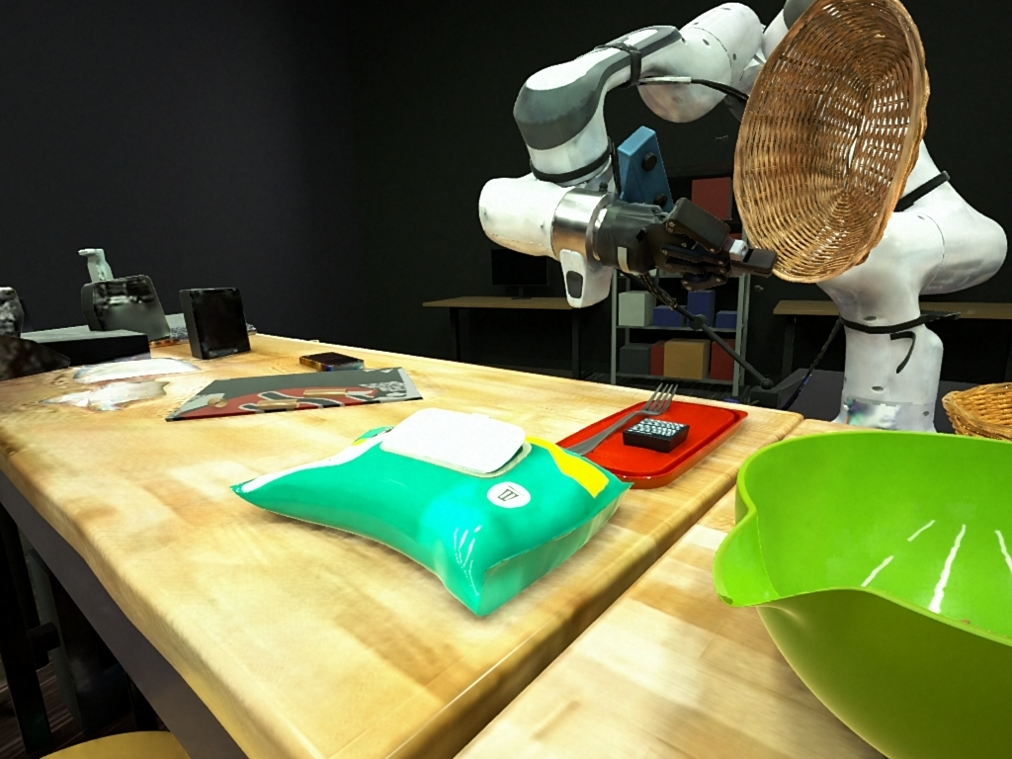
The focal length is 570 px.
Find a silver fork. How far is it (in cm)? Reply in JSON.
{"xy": [588, 443], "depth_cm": 51.1}
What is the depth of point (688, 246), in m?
0.568
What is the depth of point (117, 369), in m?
1.015
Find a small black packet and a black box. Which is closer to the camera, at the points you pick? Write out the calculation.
Small black packet: at (663, 439), depth ~ 48.4 cm
Black box: at (212, 312), depth ~ 108.7 cm
Comparison: 48.4 < 108.7
Answer: small black packet
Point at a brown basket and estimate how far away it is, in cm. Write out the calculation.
Location: (877, 63)
Opposite edges: (743, 114), (917, 159)
Size in the image = sqrt((917 - 743)**2 + (159 - 114)**2) = 180 px
True size ~ 15.5 cm
Depth = focal length * true size / size in the image = 570 * 15.5 / 180 = 49.1 cm
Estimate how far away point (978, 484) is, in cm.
28.1
